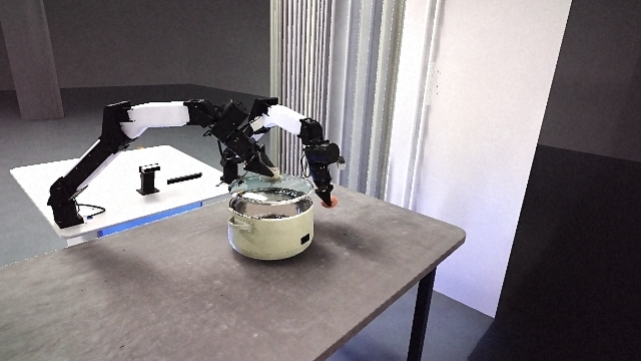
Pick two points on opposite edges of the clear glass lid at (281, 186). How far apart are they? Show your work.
Physical size ≈ 23.8 cm
Edge pixels: (228, 186), (313, 186)
Apparent size = 313 − 228 = 85 px
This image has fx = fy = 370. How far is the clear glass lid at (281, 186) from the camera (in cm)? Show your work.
Depth = focal length × physical size ÷ apparent size = 370 × 23.8 ÷ 85 = 103.6 cm
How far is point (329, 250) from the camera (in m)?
1.087
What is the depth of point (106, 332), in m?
0.742
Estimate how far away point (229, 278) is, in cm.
93.4
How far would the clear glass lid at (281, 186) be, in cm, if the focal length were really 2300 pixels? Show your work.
Depth = focal length × physical size ÷ apparent size = 2300 × 23.8 ÷ 85 = 644.0 cm
